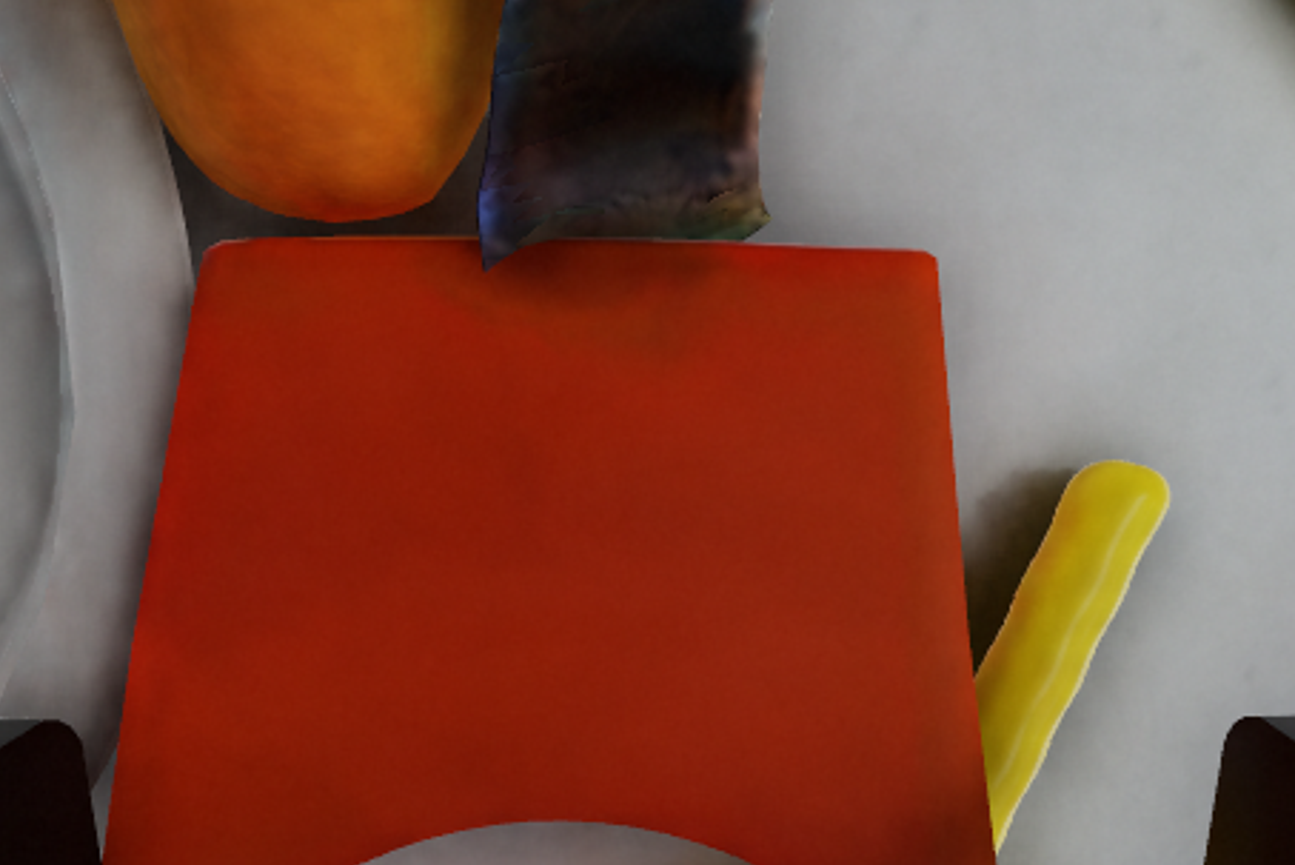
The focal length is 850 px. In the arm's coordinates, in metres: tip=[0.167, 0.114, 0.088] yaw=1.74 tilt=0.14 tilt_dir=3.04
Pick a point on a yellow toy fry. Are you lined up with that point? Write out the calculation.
Yellow toy fry: at (1053, 632)
Going straight down, the gripper lands at: (652, 698)
Error right in the image ≈ 0.042 m
Error up in the image ≈ 0.008 m
Image right, in the arm's axes = (cos(yaw), sin(yaw)) = (cos(1.74), sin(1.74)) = (-0.168, 0.986)
Image up, in the arm's axes = (-sin(yaw), cos(yaw)) = (-0.986, -0.168)
Move = error right · image right + error up · image up = 0.042 · (-0.168, 0.986) + 0.008 · (-0.986, -0.168) = (-0.015, 0.040) m
Goal = tip + move = (0.167, 0.114) + (-0.015, 0.040) = (0.152, 0.154) m
Length of the move = √((-0.015)² + 0.040²) = 0.043 m
Lined up (within 0.02 m)? 0.043 ≥ 0.02, so no
